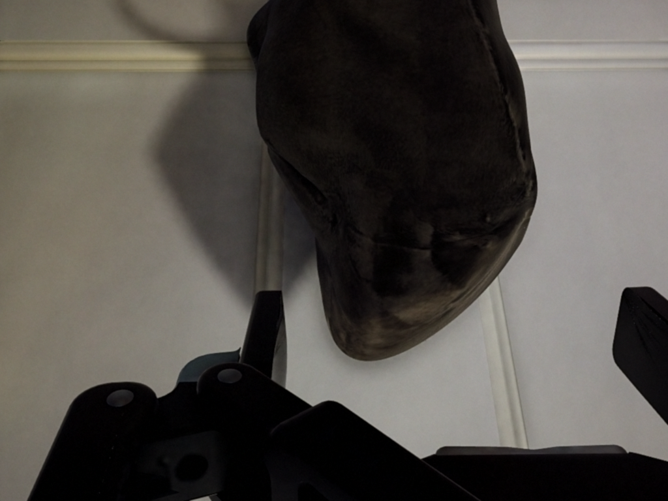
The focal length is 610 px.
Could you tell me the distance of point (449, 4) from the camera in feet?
0.695

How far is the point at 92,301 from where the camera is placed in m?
0.301

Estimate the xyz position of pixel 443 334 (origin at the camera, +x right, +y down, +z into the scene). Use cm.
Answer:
(5.1, 3.9, 28.2)

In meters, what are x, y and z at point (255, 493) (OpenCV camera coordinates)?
(-0.015, 0.045, 0.113)

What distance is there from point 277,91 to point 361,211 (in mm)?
53

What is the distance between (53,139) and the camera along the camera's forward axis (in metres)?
0.353

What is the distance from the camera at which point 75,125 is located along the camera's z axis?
35.9 centimetres

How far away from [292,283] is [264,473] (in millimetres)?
181

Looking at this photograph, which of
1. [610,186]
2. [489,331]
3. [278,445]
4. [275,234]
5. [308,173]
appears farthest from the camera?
[610,186]

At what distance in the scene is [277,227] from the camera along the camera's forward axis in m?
0.313

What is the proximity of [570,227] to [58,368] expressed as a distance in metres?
0.267

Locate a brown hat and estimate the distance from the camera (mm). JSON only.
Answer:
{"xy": [348, 115], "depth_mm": 209}

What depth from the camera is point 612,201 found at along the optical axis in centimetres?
33.4

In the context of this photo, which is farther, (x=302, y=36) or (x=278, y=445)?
(x=302, y=36)

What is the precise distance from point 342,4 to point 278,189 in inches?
4.86

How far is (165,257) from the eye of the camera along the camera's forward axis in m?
0.314

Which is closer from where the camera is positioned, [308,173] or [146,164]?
[308,173]

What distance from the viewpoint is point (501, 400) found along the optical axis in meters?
0.269
